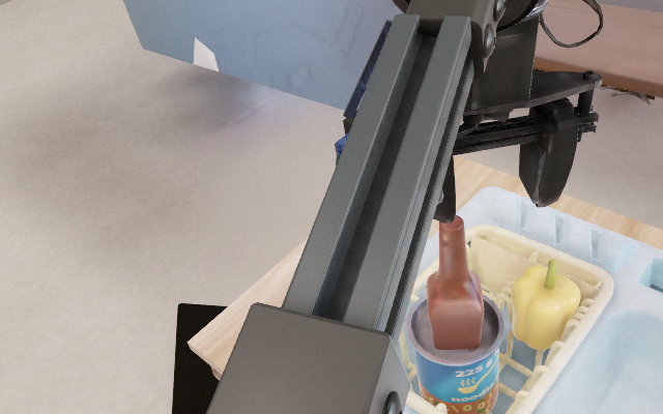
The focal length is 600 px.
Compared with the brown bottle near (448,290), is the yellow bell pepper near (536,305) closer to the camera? no
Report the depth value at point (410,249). about 13.3 cm
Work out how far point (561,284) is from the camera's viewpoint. about 45.2 cm
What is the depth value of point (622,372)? about 47.6 cm
